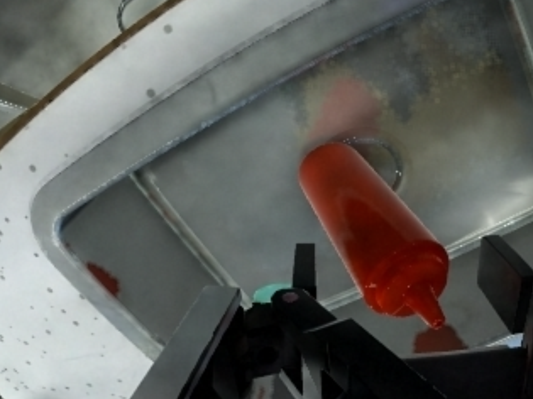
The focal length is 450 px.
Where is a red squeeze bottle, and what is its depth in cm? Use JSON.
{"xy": [395, 284], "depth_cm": 14.8}
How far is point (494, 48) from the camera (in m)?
0.197
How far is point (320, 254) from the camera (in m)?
0.259
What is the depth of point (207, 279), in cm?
25.2
